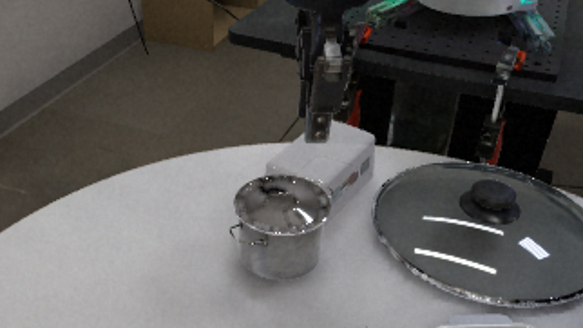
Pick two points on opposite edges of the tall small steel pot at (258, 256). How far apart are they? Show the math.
Real span ≈ 8.4 cm
Edges: (239, 249), (320, 252)
Span in pixels = sqrt((320 - 239)^2 + (252 - 249)^2) = 81 px
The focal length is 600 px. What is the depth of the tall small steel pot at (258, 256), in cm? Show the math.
Depth = focal length * real span / span in pixels = 600 * 8.4 / 81 = 62.2 cm
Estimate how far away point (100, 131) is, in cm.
229.2
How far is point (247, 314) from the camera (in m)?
0.589
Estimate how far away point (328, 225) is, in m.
0.695
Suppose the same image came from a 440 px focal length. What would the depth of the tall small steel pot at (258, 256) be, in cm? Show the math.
Depth = focal length * real span / span in pixels = 440 * 8.4 / 81 = 45.6 cm
